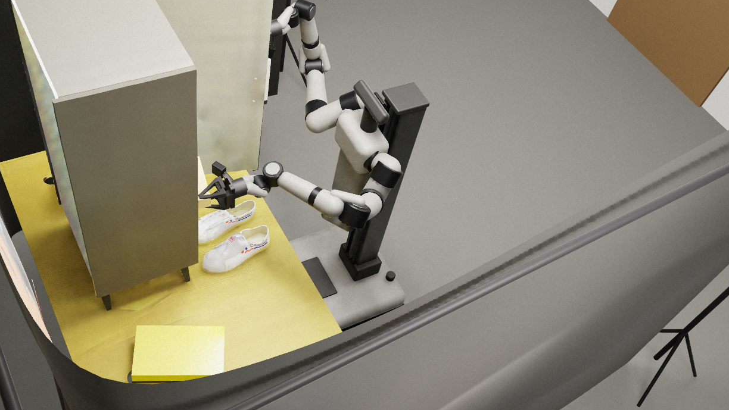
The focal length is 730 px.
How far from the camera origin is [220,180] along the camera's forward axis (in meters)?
2.183

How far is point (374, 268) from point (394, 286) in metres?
0.122

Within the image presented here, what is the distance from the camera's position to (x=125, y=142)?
69.18 inches

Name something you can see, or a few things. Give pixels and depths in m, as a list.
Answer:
- white canvas shoe (257, 239): 2.545 m

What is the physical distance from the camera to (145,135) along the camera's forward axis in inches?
69.77

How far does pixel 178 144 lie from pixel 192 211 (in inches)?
11.97

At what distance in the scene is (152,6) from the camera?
179.9 centimetres

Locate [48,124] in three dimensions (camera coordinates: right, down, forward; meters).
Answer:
(-0.821, -0.209, 1.893)

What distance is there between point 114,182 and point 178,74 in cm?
35.8

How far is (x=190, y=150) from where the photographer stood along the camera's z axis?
6.231 feet

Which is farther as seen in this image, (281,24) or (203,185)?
(281,24)

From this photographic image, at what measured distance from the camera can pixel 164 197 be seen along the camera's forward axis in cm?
199.1

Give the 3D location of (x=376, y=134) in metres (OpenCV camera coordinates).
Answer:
(0.041, -0.237, 2.442)

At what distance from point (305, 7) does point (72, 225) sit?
1038 millimetres

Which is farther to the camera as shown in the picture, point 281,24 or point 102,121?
point 281,24

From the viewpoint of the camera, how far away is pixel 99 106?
1629 millimetres

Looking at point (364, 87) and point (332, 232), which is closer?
point (364, 87)

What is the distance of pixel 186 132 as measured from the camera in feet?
6.026
